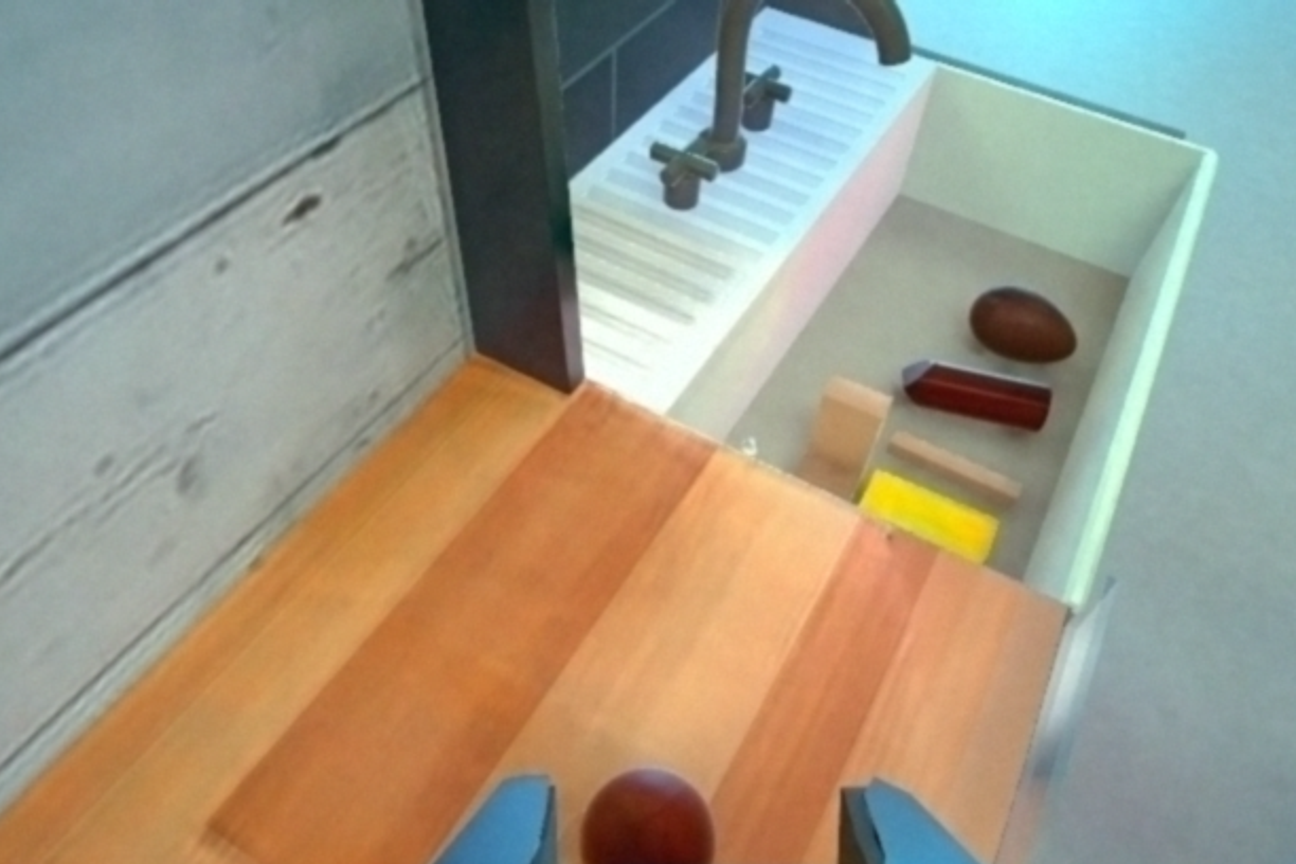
Teleop here, how wide is the dark brown egg so I can set the jaws? Measure in centimeters. A rough figure will do.
Maybe 4 cm.
camera to the dark brown egg distance pls
Measure in centimeters. A rough figure will do.
The depth is 49 cm.
